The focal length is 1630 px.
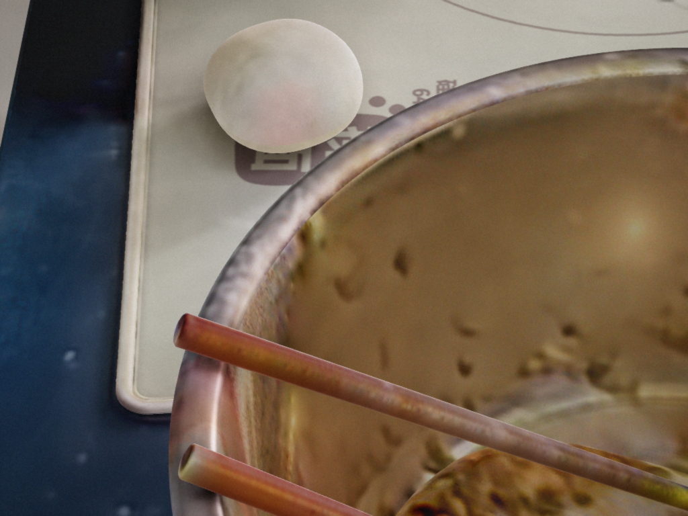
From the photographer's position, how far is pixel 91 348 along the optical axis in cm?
56.4

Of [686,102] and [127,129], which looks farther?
[127,129]

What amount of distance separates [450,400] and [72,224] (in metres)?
0.171

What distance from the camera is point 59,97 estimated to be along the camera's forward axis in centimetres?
65.9

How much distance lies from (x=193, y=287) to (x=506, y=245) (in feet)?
0.414

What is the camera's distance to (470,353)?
0.521 m

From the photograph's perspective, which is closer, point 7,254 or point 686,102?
point 686,102

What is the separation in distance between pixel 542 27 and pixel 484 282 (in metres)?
0.197

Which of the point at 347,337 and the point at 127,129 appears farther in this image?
the point at 127,129

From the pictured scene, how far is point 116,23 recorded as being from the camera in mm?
692

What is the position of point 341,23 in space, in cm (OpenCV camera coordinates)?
(-0.1, -9.8, 68.3)

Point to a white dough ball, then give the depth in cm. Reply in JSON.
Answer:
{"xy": [313, 90], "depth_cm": 60.8}

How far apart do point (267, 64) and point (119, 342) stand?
0.124 metres

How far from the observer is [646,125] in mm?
495

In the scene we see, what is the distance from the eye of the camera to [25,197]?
2.028 ft

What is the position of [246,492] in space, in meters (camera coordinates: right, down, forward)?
(-0.022, 0.054, 0.376)

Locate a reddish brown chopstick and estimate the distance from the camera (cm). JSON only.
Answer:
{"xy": [263, 352], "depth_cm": 40.5}

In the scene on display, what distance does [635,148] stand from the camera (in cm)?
49.9

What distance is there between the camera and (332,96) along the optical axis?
611 mm

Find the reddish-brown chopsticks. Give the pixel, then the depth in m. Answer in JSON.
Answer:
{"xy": [268, 490], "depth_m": 0.377}
